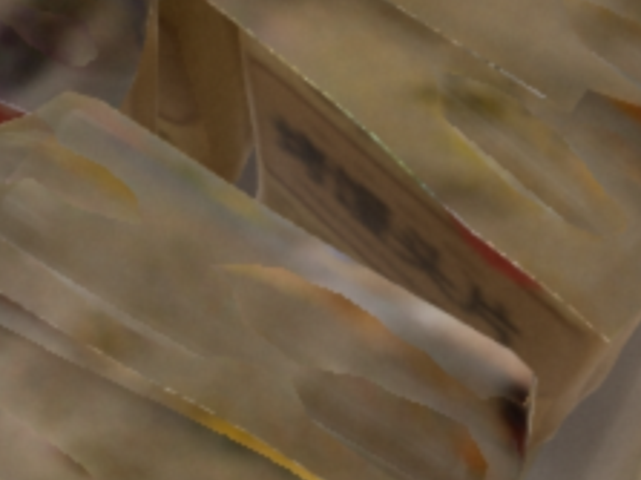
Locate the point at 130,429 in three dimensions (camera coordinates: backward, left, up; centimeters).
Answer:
(-12.9, 1.6, -1.7)

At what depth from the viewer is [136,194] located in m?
0.132

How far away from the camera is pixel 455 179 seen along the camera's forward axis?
0.462ft

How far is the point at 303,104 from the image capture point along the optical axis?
16.3cm

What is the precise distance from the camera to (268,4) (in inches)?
5.88

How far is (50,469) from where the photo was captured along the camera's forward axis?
0.422 ft

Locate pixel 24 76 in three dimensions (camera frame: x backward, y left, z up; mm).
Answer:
(-149, 29, 16)

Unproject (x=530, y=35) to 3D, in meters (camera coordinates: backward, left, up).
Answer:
(-0.143, -0.021, 0.020)

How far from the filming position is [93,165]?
0.132 metres

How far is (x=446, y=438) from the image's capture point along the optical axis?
129mm

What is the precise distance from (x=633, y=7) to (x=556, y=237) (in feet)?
0.084

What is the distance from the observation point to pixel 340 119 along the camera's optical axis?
158mm

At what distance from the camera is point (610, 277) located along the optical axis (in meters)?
0.134
